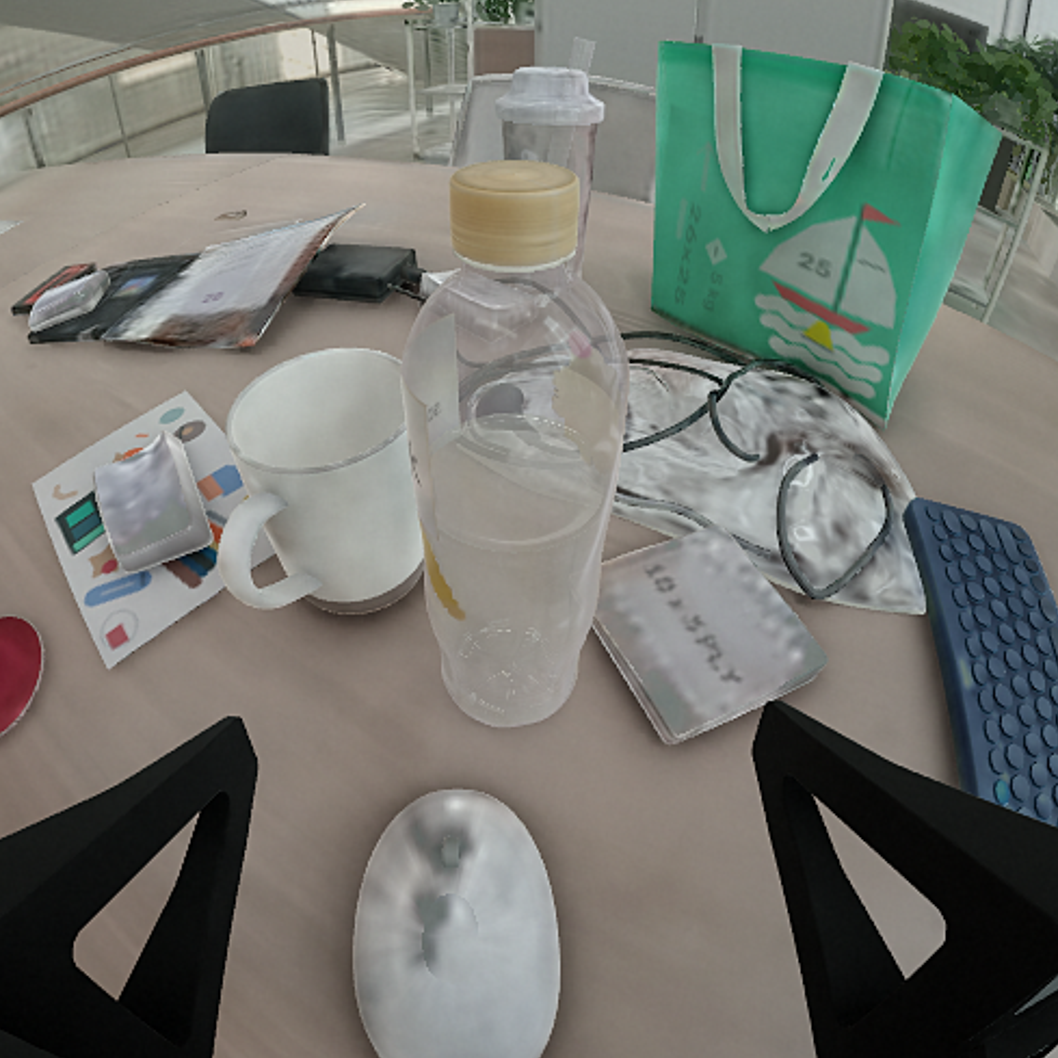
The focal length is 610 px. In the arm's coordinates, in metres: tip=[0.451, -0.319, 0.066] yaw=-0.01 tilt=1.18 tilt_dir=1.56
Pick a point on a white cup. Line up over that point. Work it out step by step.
White cup: at (316, 444)
Where the gripper would land: (504, 859)
Offset right in the image: about -0.096 m
Offset up in the image: about 0.202 m
Image right, in the arm's axes = (cos(yaw), sin(yaw)) = (cos(-0.01), sin(-0.01)) = (1.000, -0.010)
Image up, in the arm's axes = (-sin(yaw), cos(yaw)) = (0.010, 1.000)
Move = offset right * image right + offset up * image up = -0.096 * (1.000, -0.010) + 0.202 * (0.010, 1.000) = (-0.094, 0.203) m
Goal = tip + move = (0.451, -0.319) + (-0.094, 0.203) = (0.357, -0.116) m
Length of the move = sqrt((-0.094)^2 + 0.203^2) = 0.224 m
Lined up before the move (within 0.02 m)? 0.224 >= 0.02, so no
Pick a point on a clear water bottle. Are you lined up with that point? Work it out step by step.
Clear water bottle: at (490, 505)
Where the gripper would land: (504, 859)
Offset right in the image: about -0.002 m
Offset up in the image: about 0.066 m
Image right, in the arm's axes = (cos(yaw), sin(yaw)) = (cos(-0.01), sin(-0.01)) = (1.000, -0.010)
Image up, in the arm's axes = (-sin(yaw), cos(yaw)) = (0.010, 1.000)
Move = offset right * image right + offset up * image up = -0.002 * (1.000, -0.010) + 0.066 * (0.010, 1.000) = (-0.001, 0.066) m
Goal = tip + move = (0.451, -0.319) + (-0.001, 0.066) = (0.450, -0.253) m
Length of the move = sqrt((-0.001)^2 + 0.066^2) = 0.066 m
Lined up (within 0.02 m)? 0.066 >= 0.02, so no
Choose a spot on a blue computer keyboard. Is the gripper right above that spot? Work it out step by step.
Blue computer keyboard: at (1013, 695)
Where the gripper would land: (504, 859)
Offset right in the image: about 0.284 m
Offset up in the image: about 0.045 m
Image right, in the arm's axes = (cos(yaw), sin(yaw)) = (cos(-0.01), sin(-0.01)) = (1.000, -0.010)
Image up, in the arm's axes = (-sin(yaw), cos(yaw)) = (0.010, 1.000)
Move = offset right * image right + offset up * image up = 0.284 * (1.000, -0.010) + 0.045 * (0.010, 1.000) = (0.284, 0.042) m
Goal = tip + move = (0.451, -0.319) + (0.284, 0.042) = (0.735, -0.277) m
Length of the move = sqrt(0.284^2 + 0.042^2) = 0.287 m
Lined up (within 0.02 m)? 0.287 >= 0.02, so no
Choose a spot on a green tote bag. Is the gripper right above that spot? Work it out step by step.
Green tote bag: at (838, 187)
Where the gripper would land: (504, 859)
Offset right in the image: about 0.245 m
Offset up in the image: about 0.357 m
Image right, in the arm's axes = (cos(yaw), sin(yaw)) = (cos(-0.01), sin(-0.01)) = (1.000, -0.010)
Image up, in the arm's axes = (-sin(yaw), cos(yaw)) = (0.010, 1.000)
Move = offset right * image right + offset up * image up = 0.245 * (1.000, -0.010) + 0.357 * (0.010, 1.000) = (0.249, 0.355) m
Goal = tip + move = (0.451, -0.319) + (0.249, 0.355) = (0.700, 0.036) m
Length of the move = sqrt(0.249^2 + 0.355^2) = 0.434 m
Lined up (within 0.02 m)? 0.434 >= 0.02, so no
